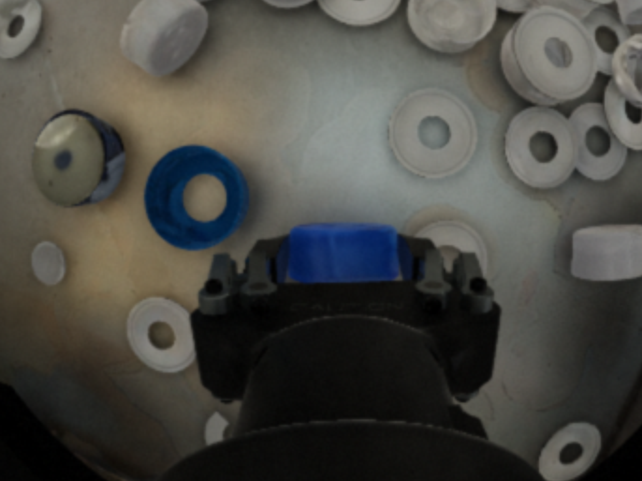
Find the distance between the spot at (525, 62) and the camera. (Unit: cm) Reply in plain English.
The spot at (525, 62) sits 22.0 cm from the camera.
what is distance of the blue cap at (176, 219) to the camera
(Unit: cm) Reply in plain English.
The blue cap at (176, 219) appears at a camera distance of 26.8 cm.
Which of the spot at (100, 193) or the white cap at (163, 40) is the shorter distance from the camera? Reply in plain English.
Looking at the spot at (100, 193) and the white cap at (163, 40), the camera sits closer to the white cap at (163, 40).
Work out how far the spot at (133, 281) is from the camera's viewpoint. (Unit: cm) Reply in plain English.
Looking through the camera, the spot at (133, 281) is about 27.5 cm away.
What's the z-distance of the white washer at (558, 21) from the camera (cm)? Reply in plain English.
From the viewpoint of this photo, the white washer at (558, 21) is 21.6 cm away.
Okay, the spot at (81, 304) versus the spot at (244, 427): which one's closer to the camera? Reply in plain English.
In the comparison between the spot at (81, 304) and the spot at (244, 427), the closer to the camera is the spot at (244, 427).
distance camera the spot at (330, 122)
(Unit: cm) Reply in plain English.
In this image, the depth of the spot at (330, 122) is roughly 26.1 cm.
What's the camera's distance to the spot at (219, 128) (cm)? Reply in plain English.
Along the camera's viewing axis, the spot at (219, 128) is 26.4 cm out.
